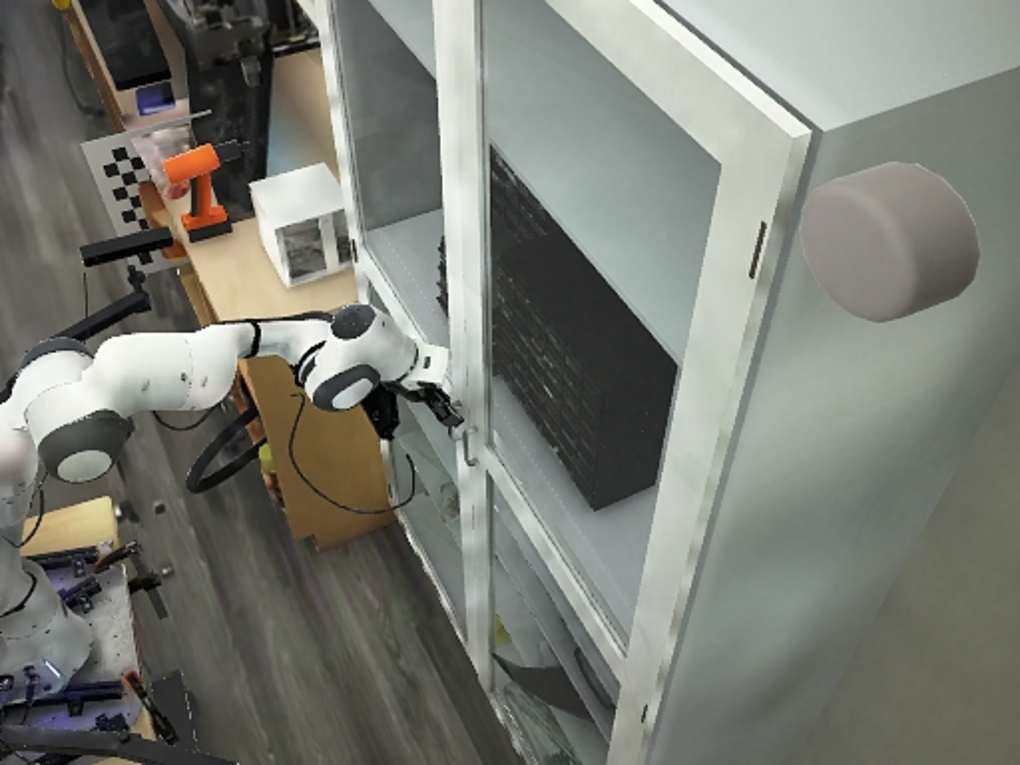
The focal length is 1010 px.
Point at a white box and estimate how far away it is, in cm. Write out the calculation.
Location: (297, 218)
Edges: (289, 171), (319, 278)
Span in the image = √((319 − 289)² + (278 − 171)²) = 111 px
Physical span ≈ 26.0 cm
Distance = focal length × physical span / span in the image = 1010 × 26.0 / 111 = 236.6 cm
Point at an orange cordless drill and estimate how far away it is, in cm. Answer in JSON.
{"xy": [196, 228], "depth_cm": 248.3}
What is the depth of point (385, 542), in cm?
305.3
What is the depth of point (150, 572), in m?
2.018
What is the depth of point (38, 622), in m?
1.662
